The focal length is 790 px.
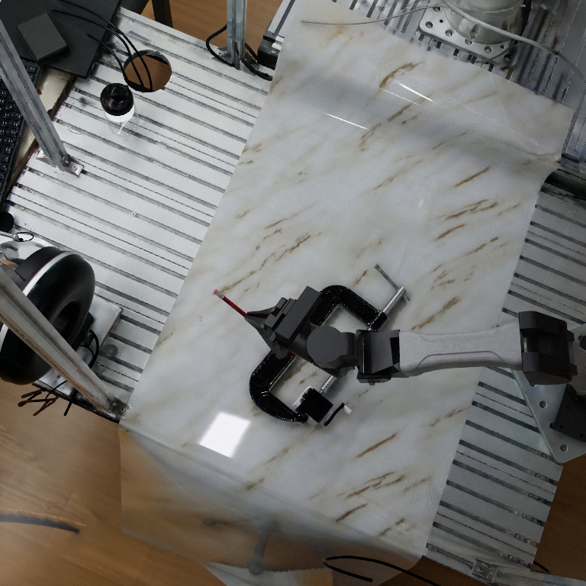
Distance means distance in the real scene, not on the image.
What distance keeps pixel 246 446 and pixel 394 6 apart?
0.978m

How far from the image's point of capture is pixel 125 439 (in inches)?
59.27

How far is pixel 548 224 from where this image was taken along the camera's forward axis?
64.17 inches

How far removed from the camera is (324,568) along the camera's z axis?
1.677m

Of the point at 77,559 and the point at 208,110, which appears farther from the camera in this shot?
the point at 77,559

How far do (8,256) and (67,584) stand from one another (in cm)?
104.5

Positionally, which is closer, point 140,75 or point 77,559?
point 77,559

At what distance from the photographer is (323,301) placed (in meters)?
1.538

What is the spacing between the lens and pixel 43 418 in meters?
2.177

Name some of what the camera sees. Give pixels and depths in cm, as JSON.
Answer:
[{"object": "clear pump bottle", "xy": [121, 123], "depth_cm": 155.8}, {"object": "power brick", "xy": [29, 30], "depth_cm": 163.5}]

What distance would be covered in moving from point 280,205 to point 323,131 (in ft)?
0.628

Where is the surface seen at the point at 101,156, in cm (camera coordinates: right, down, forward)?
(-39.2, -28.0, 160.9)

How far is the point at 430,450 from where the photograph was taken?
4.875ft

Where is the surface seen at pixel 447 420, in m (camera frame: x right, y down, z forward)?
(0.295, 0.244, 1.503)

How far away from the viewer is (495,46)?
5.385 ft

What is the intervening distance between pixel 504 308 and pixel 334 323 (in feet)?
1.132

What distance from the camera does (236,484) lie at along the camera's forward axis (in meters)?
1.462

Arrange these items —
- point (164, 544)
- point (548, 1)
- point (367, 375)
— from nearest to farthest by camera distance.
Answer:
point (367, 375)
point (548, 1)
point (164, 544)
